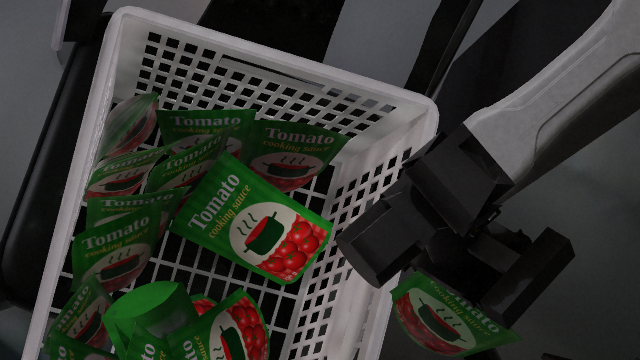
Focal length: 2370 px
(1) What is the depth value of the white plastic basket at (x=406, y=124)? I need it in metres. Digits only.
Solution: 2.61
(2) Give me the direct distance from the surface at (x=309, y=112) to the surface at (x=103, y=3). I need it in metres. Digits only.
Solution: 0.28
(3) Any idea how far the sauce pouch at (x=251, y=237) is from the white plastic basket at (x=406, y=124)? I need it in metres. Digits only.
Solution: 0.23
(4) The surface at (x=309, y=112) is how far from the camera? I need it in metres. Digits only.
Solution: 2.82
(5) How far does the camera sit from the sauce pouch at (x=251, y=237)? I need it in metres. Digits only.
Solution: 2.70
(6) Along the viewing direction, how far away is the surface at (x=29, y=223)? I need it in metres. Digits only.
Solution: 2.71
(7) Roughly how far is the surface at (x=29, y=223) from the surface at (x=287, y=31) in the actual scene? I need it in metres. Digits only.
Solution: 0.38
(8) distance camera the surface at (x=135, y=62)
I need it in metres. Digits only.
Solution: 2.63
